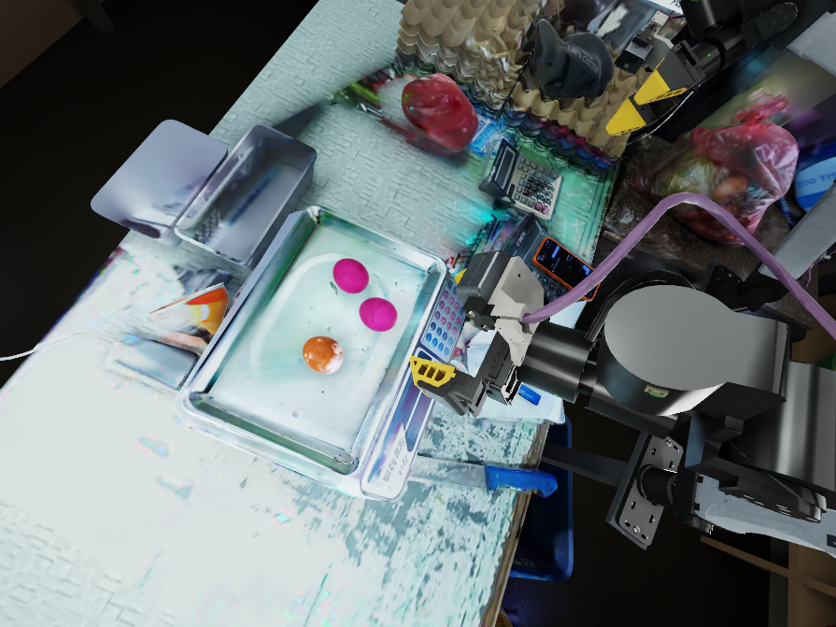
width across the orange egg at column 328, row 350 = 2.0 inches.
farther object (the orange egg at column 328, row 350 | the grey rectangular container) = The grey rectangular container.
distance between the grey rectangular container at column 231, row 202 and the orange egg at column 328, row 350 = 17.4 inches.
